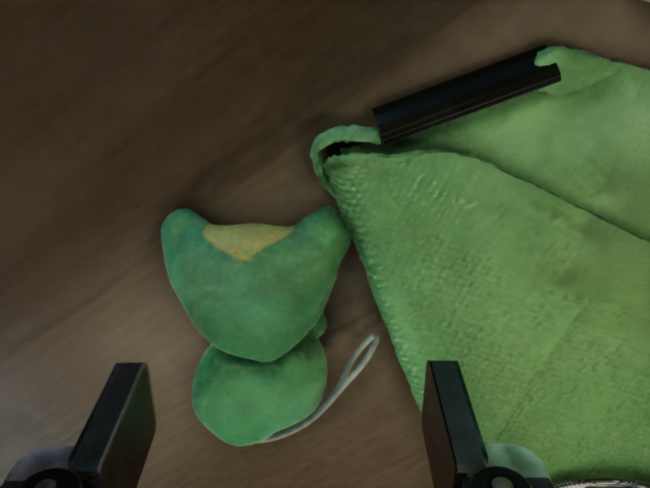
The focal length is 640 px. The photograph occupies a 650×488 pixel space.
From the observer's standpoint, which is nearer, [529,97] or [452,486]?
[452,486]

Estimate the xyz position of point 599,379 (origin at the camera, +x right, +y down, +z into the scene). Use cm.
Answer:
(8.8, 4.3, 20.7)

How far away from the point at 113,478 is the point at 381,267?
0.09 m

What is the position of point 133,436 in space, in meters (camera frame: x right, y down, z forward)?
(-0.044, 0.044, 0.147)

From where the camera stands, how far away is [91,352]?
202 millimetres

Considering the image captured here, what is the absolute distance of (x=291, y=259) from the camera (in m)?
0.16

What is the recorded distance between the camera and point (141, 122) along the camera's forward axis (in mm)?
170

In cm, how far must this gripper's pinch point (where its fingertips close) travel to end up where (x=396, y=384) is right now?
5.3

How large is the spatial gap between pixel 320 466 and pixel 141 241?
10.2 cm

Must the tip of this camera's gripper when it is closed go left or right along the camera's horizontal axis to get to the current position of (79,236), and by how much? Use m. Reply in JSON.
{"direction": "left", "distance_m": 0.061}

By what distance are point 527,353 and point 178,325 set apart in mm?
109

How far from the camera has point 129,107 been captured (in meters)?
0.17

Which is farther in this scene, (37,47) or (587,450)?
(587,450)

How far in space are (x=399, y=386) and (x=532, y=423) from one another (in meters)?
0.05

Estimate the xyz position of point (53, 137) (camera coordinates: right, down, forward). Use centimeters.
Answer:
(-7.3, -2.8, 17.2)

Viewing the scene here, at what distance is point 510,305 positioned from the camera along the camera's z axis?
193mm

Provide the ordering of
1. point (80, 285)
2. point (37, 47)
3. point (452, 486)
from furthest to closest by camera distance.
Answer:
1. point (80, 285)
2. point (37, 47)
3. point (452, 486)

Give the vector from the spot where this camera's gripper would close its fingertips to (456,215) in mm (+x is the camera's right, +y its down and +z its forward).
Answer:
(45, -42, 7)

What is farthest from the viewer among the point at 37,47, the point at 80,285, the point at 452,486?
the point at 80,285

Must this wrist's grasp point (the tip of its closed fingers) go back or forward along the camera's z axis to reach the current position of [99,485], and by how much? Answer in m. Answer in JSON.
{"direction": "back", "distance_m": 0.044}

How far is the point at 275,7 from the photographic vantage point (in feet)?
0.52

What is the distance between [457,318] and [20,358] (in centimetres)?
13.7

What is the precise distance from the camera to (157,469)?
8.84 inches

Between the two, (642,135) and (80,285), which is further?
(80,285)

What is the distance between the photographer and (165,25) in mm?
160

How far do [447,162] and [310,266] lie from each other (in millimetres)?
45

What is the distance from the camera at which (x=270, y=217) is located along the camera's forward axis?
0.18 metres
